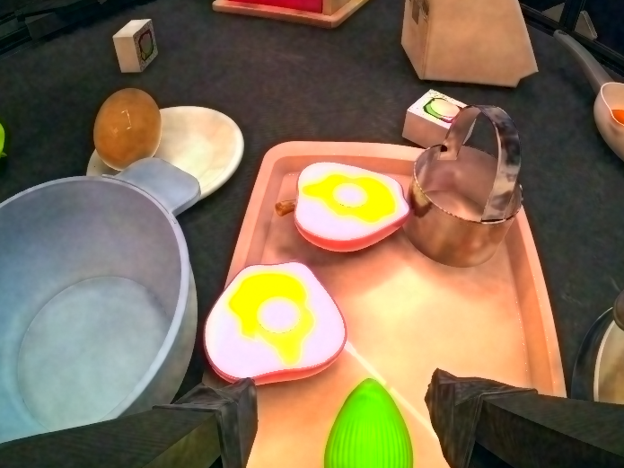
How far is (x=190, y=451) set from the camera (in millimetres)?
56

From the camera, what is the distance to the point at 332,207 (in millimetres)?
188

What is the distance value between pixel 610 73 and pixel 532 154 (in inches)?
10.18

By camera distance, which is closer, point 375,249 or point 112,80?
point 375,249

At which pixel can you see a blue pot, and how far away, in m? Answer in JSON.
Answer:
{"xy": [41, 295], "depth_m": 0.177}

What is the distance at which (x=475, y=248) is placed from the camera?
0.186 metres

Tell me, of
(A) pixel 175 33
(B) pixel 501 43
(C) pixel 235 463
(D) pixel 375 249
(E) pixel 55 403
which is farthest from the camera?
(A) pixel 175 33

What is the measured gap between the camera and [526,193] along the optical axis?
238mm

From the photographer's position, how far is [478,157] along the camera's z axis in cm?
20.8

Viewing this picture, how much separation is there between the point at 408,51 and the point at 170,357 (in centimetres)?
31.8

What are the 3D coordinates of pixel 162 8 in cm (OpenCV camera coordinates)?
(-18.2, -27.1, 43.0)

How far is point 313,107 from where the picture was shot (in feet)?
0.944

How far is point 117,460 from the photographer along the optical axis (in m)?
0.042

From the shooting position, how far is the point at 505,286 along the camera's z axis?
0.628ft

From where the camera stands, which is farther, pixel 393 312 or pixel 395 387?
pixel 393 312

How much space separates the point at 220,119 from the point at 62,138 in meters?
0.127

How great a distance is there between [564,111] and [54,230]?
38.1 cm

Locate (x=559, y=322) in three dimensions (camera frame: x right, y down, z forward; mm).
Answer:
(124, 45, 181)
